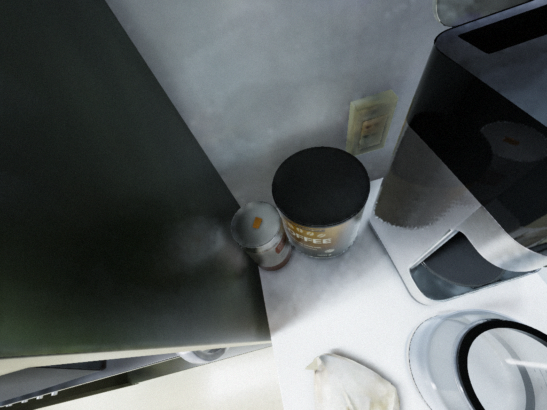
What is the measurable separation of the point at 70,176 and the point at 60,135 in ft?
0.08

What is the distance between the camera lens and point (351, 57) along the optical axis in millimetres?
347

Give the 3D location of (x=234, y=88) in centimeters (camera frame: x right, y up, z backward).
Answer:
(-5.8, 17.5, -34.8)

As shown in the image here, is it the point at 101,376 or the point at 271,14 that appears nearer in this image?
the point at 271,14

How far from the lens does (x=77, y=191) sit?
5.30 inches

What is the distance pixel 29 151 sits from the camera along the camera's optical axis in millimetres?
115

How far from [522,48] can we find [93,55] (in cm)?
34.4

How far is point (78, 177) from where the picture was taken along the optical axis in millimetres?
138

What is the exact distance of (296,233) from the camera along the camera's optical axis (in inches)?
16.07

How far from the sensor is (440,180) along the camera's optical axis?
25.0 cm

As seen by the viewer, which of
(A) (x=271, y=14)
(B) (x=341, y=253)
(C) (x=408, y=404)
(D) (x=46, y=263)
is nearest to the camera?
(D) (x=46, y=263)

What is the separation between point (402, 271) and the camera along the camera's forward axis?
1.367ft

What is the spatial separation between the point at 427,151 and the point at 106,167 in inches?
11.97

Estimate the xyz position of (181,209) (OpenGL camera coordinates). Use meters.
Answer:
(-0.104, -0.005, -0.261)

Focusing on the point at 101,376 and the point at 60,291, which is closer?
the point at 60,291

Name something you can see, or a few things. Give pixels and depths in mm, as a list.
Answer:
- coffee canister (332, 242): 408 mm
- lidded container (273, 258): 427 mm

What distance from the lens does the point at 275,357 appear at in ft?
1.35

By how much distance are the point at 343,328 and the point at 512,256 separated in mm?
289
